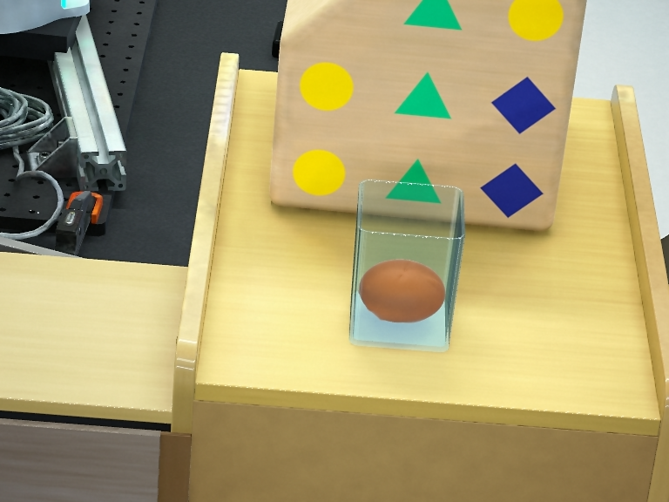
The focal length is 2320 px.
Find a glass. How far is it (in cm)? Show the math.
Position in the image: (417, 306)
Edge pixels: (400, 349), (414, 183)
Size in the image = √((414 − 400)² + (349 − 183)²) = 167 px
True size ≈ 9.6 cm
Distance = focal length × true size ÷ size in the image = 2320 × 9.6 ÷ 167 = 133.4 cm
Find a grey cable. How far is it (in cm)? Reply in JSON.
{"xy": [18, 109], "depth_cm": 209.4}
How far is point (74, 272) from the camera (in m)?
1.404
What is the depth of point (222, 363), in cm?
129.5
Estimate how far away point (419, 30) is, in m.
1.374
